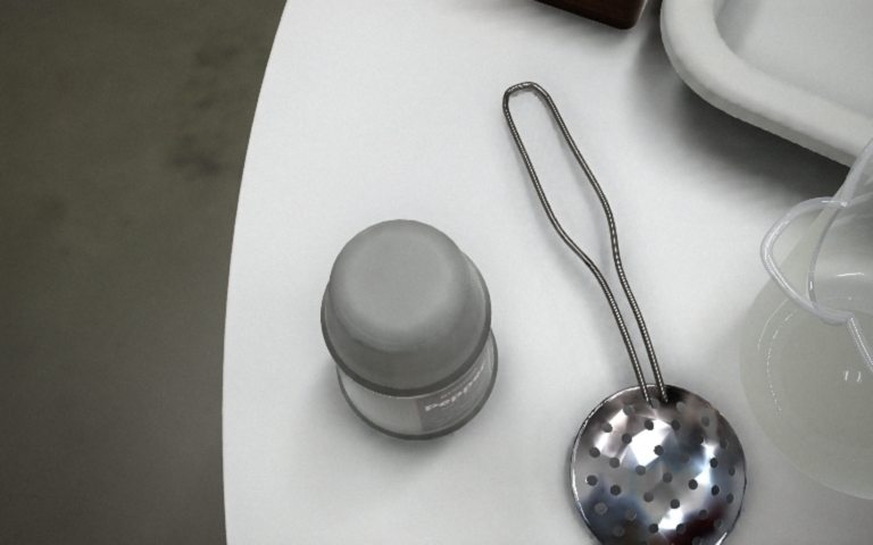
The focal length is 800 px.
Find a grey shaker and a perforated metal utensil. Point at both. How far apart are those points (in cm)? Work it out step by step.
Grey shaker: pixel (409, 362), depth ≈ 16.0 cm
Perforated metal utensil: pixel (642, 446), depth ≈ 20.4 cm
Offset across the image ≈ 6.4 cm
Depth offset = 20.4 − 16.0 = 4.4 cm
Straight-line distance = √(offset across the image² + depth offset²) = √(6.4² + 4.4²) = 7.8 cm
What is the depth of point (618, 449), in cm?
20.4
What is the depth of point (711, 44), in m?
0.220
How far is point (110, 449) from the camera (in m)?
0.952
